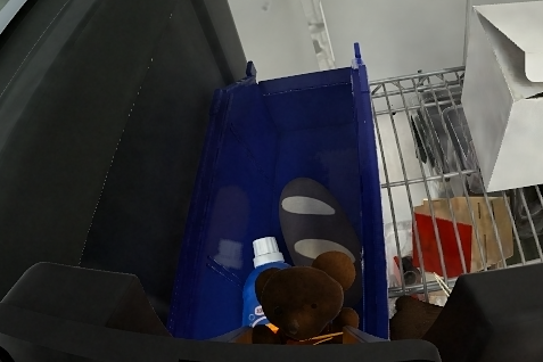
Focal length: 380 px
[INFO] the white cardboard box @ <519, 65> sideways correction: Right by 18.2 cm
[INFO] the white cardboard box @ <519, 65> z distance from camera: 26.4 cm
